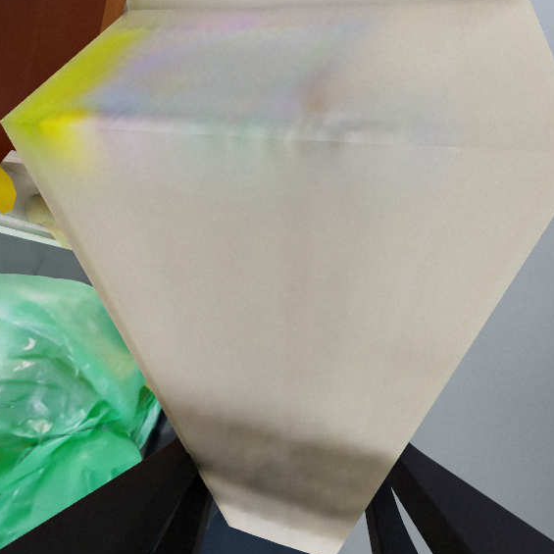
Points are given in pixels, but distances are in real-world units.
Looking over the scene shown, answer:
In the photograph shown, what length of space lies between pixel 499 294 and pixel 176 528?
0.333 ft

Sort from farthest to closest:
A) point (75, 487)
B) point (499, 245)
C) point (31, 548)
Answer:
point (75, 487), point (31, 548), point (499, 245)

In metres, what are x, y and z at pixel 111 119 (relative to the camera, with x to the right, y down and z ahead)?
(-0.013, -0.013, 0.026)

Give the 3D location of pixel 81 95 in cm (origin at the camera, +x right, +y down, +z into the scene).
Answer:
(-1.7, -1.6, 2.9)

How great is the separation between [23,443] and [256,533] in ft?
1.940

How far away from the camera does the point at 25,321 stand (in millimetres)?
523

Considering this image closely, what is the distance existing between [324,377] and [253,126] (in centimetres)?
2.8

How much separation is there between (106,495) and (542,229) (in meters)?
0.076

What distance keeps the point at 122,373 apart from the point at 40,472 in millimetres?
201

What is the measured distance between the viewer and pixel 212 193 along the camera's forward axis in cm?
2.6

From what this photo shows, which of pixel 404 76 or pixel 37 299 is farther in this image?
pixel 37 299

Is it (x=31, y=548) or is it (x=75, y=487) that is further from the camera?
(x=75, y=487)

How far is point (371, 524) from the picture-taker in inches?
3.10

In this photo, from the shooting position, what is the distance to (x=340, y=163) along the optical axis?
21 millimetres

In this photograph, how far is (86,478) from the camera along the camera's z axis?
0.554m

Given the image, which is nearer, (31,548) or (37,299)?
(31,548)

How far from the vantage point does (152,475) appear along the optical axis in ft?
0.198

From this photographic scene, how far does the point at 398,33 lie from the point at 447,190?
0.059ft

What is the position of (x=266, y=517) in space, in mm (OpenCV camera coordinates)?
(-3, 79, 88)

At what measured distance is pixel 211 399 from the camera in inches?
1.91

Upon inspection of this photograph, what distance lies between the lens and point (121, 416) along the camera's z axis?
0.632 m

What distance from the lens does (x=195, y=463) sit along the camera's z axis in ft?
0.241

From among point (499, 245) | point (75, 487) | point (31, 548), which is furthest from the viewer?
point (75, 487)
